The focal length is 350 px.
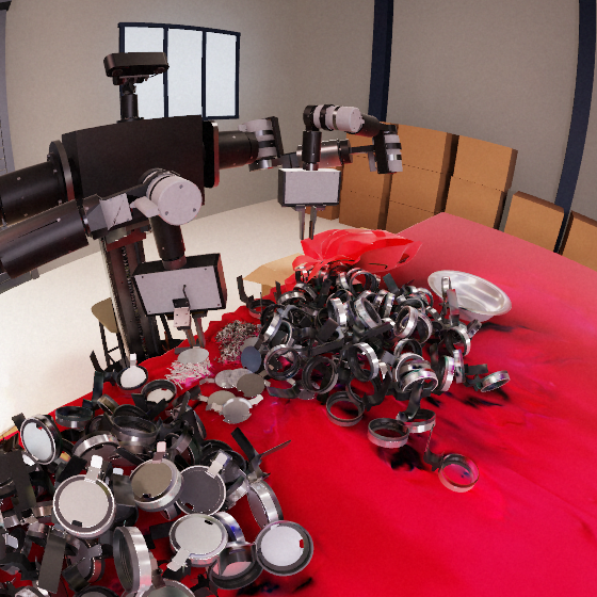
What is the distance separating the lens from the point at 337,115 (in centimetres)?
66.7

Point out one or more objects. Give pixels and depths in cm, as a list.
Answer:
- red sheet (324, 246): 107.8 cm
- loose handle ring (360, 375): 65.2 cm

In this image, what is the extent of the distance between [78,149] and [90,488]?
66.0 centimetres

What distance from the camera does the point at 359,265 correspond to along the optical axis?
978mm

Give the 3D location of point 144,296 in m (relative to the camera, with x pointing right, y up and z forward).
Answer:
(-0.250, 0.006, 0.533)

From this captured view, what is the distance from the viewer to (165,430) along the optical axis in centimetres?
48.6

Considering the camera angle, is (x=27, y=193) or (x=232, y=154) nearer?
(x=27, y=193)

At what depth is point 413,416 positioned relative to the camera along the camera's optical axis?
0.584 meters

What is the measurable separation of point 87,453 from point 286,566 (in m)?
0.299

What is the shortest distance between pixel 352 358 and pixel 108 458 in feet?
1.536

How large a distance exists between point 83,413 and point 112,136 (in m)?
0.586

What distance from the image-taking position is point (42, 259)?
33.6cm

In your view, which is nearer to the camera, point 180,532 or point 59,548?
point 59,548

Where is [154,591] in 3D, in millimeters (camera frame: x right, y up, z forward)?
(-147, -293, 245)

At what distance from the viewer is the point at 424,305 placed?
0.805m

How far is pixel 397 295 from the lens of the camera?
2.797 ft

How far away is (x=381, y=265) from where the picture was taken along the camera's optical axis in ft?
3.369

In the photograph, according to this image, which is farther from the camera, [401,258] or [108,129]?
[401,258]
